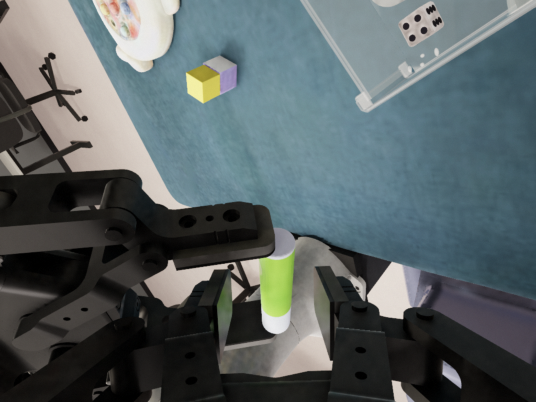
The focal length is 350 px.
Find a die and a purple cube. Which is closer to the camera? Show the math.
Die: pixel (425, 17), depth ≈ 18.7 cm
Purple cube: pixel (219, 63), depth ≈ 52.1 cm
Comparison: 18.7 < 52.1
Closer: die
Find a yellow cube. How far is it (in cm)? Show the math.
Location: (200, 86)
Edges: (202, 65), (205, 102)
Apparent size = √((205 − 202)² + (102 − 65)²) = 37 px
Physical size ≈ 5.4 cm
Distance = focal length × physical size ÷ apparent size = 350 × 5.4 ÷ 37 = 51.1 cm
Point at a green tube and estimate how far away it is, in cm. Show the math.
Location: (271, 298)
Edges: (259, 271), (293, 273)
Apparent size = √((293 − 259)² + (273 − 271)²) = 34 px
Physical size ≈ 1.4 cm
Distance = focal length × physical size ÷ apparent size = 350 × 1.4 ÷ 34 = 14.4 cm
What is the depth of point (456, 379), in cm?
54.0
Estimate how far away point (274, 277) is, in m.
0.141
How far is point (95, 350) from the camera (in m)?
0.093
